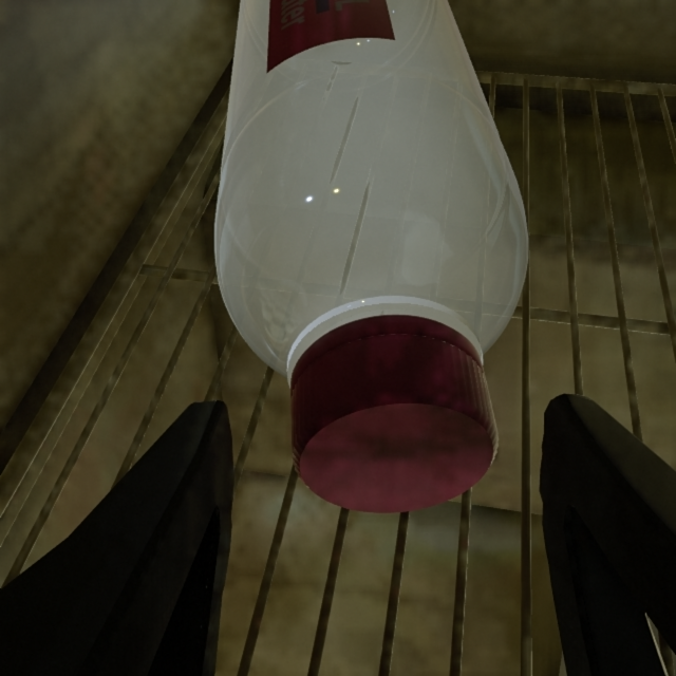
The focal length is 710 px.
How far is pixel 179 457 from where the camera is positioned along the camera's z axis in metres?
0.08

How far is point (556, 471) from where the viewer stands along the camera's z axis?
0.315 feet

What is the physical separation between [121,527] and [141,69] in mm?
154

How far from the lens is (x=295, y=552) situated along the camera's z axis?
1.025 ft

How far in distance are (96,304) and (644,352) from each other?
18.8cm

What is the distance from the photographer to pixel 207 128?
0.742 feet

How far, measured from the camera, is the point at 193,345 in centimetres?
26.2

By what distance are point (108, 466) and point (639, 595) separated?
162 millimetres

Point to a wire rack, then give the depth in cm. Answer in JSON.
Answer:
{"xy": [594, 320], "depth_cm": 16.9}

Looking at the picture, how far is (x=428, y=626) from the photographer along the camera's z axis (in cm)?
29.0

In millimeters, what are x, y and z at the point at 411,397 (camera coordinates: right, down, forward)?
(10, 8, 95)

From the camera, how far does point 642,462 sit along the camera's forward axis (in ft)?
0.26

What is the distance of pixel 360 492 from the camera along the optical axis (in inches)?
4.34

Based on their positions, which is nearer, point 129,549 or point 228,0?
point 129,549

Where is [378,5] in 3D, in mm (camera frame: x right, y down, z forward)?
(8, -68, 145)

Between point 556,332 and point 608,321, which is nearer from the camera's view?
point 608,321

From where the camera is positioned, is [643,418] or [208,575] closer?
[208,575]

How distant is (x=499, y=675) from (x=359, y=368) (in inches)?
8.93
